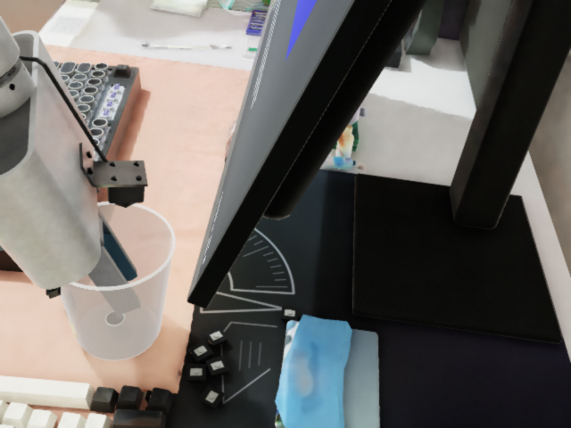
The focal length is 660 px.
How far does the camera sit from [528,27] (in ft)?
1.762

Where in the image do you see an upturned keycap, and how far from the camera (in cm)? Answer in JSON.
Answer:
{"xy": [208, 398], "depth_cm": 49.3}

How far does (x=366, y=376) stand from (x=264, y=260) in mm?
157

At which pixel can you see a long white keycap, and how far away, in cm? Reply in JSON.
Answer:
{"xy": [45, 394], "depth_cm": 47.8}

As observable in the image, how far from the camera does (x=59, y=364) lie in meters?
0.510

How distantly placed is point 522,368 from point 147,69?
590 millimetres

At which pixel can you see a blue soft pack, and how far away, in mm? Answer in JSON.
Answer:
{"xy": [295, 397], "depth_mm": 489}

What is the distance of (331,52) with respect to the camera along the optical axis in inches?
11.45

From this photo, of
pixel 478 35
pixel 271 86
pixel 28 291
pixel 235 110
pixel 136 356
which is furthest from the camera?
pixel 478 35

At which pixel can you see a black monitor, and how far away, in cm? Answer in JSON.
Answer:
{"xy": [421, 237], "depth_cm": 65.7}

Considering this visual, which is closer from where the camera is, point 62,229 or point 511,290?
point 62,229

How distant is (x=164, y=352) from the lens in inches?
20.80

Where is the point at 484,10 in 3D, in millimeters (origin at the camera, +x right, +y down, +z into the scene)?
(270, -276, 888)

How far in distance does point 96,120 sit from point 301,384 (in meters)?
0.377

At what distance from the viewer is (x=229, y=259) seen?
0.384 m

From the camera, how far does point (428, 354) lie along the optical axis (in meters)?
0.558

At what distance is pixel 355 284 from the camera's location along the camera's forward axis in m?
0.598

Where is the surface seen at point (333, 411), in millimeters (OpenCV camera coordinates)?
(35, 145, 481)

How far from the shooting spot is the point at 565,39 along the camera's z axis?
1.767ft

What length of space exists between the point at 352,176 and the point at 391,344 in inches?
9.32

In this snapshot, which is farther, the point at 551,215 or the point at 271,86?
the point at 551,215
